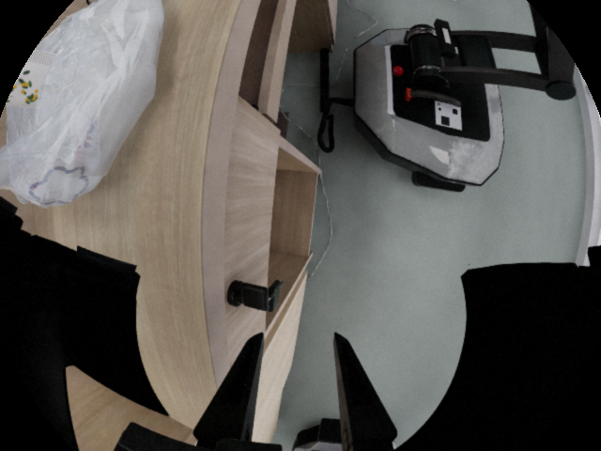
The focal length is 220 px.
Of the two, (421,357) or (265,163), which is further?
(421,357)

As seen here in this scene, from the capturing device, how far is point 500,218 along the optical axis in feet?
2.141

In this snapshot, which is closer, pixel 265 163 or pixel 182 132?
pixel 182 132

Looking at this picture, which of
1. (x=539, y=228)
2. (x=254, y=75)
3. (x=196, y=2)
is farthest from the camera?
(x=539, y=228)

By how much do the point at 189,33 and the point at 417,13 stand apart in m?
1.157

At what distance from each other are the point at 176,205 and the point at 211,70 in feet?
0.234

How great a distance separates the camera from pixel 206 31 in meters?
0.082

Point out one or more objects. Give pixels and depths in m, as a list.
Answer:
- white shopping bag (77,133): 0.062 m

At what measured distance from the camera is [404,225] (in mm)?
752

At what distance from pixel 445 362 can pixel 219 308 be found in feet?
3.955

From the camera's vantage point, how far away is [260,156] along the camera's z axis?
197mm

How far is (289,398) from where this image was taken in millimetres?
1003

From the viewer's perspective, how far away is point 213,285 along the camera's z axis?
4.53 inches

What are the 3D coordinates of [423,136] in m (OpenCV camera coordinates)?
(0.328, -0.238, 0.493)

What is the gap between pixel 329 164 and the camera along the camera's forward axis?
776 millimetres

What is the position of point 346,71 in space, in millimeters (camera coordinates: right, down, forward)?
(178, -599, 701)

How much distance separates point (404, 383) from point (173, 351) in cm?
120.9

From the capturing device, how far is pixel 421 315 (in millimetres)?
784
